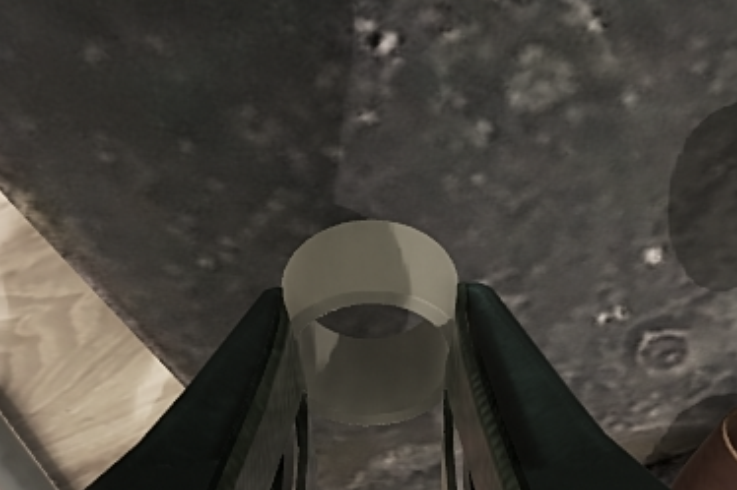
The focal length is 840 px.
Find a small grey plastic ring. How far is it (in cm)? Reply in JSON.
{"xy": [389, 252], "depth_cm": 9.3}
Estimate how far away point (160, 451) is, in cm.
6.5
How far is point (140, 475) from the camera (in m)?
0.062
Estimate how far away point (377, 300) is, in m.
0.088
